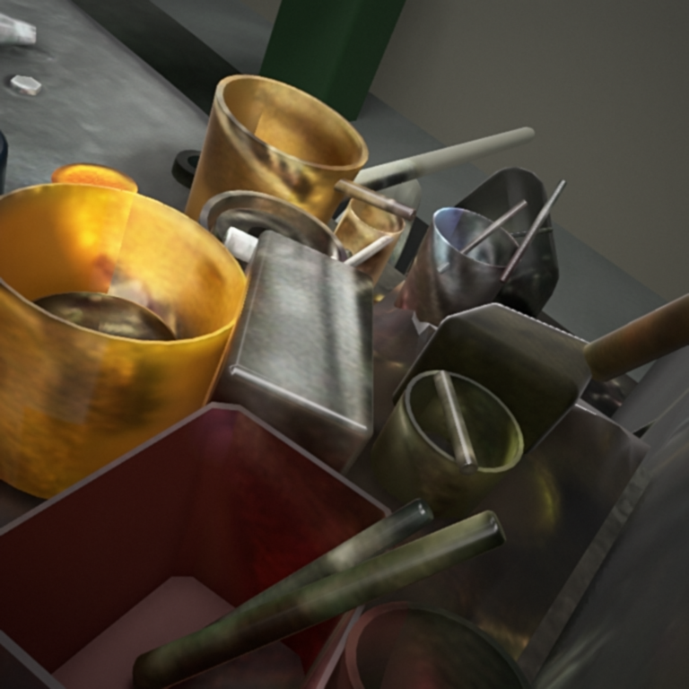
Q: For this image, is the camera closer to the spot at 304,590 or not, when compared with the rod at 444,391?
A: yes
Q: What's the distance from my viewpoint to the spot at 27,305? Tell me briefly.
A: Roughly 18.0 cm from the viewpoint.
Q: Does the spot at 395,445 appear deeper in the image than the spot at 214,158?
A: no
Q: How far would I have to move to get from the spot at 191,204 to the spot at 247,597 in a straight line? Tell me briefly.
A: It's about 19.6 cm.
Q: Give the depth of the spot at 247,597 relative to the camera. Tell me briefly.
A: Somewhere near 22.3 cm.
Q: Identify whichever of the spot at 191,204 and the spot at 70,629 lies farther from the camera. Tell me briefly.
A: The spot at 191,204 is further.
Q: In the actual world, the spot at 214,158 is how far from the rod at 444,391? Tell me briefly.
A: I get 15.6 cm.
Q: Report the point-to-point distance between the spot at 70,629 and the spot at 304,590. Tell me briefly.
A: I get 7.0 cm.
